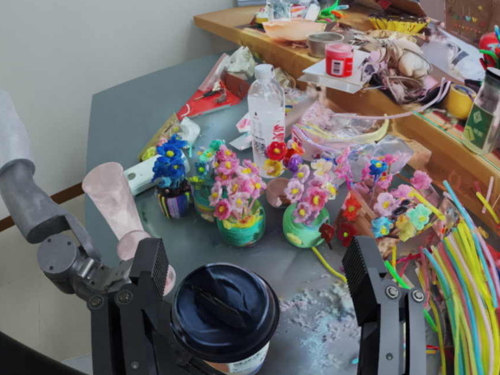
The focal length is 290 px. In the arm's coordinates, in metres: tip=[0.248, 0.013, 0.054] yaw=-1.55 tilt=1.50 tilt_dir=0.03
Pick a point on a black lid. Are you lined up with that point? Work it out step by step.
Black lid: at (211, 310)
Spot straight below the gripper: (269, 338)
Offset right in the picture ≈ -0.043 m
Offset up in the picture ≈ 0.020 m
Picture right, in the arm's axes = (cos(yaw), sin(yaw)) = (cos(-1.55), sin(-1.55)) = (0.021, -1.000)
Picture up, in the arm's axes = (-sin(yaw), cos(yaw)) = (1.000, 0.021)
Move = offset right × picture right + offset up × picture up = -0.043 × (0.021, -1.000) + 0.020 × (1.000, 0.021) = (0.019, 0.043) m
Target = tip + move = (0.248, 0.013) + (0.019, 0.043) = (0.267, 0.056) m
Distance to move = √(0.019² + 0.043²) = 0.047 m
Lined up (within 0.02 m)? 0.047 ≥ 0.02, so no
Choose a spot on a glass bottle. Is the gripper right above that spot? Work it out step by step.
Glass bottle: at (482, 115)
Spot straight below the gripper: (269, 338)
Offset right in the picture ≈ 0.341 m
Offset up in the picture ≈ 0.239 m
Picture right, in the arm's axes = (cos(yaw), sin(yaw)) = (cos(-1.55), sin(-1.55)) = (0.021, -1.000)
Picture up, in the arm's axes = (-sin(yaw), cos(yaw)) = (1.000, 0.021)
Move = offset right × picture right + offset up × picture up = 0.341 × (0.021, -1.000) + 0.239 × (1.000, 0.021) = (0.246, -0.336) m
Target = tip + move = (0.248, 0.013) + (0.246, -0.336) = (0.494, -0.323) m
Distance to move = √(0.246² + (-0.336)²) = 0.416 m
Lined up (within 0.02 m)? 0.416 ≥ 0.02, so no
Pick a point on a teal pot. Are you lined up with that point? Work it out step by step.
Teal pot: at (238, 209)
Spot straight below the gripper: (269, 338)
Offset right in the picture ≈ -0.036 m
Offset up in the picture ≈ 0.216 m
Picture right, in the arm's axes = (cos(yaw), sin(yaw)) = (cos(-1.55), sin(-1.55)) = (0.021, -1.000)
Picture up, in the arm's axes = (-sin(yaw), cos(yaw)) = (1.000, 0.021)
Move = offset right × picture right + offset up × picture up = -0.036 × (0.021, -1.000) + 0.216 × (1.000, 0.021) = (0.215, 0.041) m
Target = tip + move = (0.248, 0.013) + (0.215, 0.041) = (0.463, 0.054) m
Distance to move = √(0.215² + 0.041²) = 0.219 m
Lined up (within 0.02 m)? 0.219 ≥ 0.02, so no
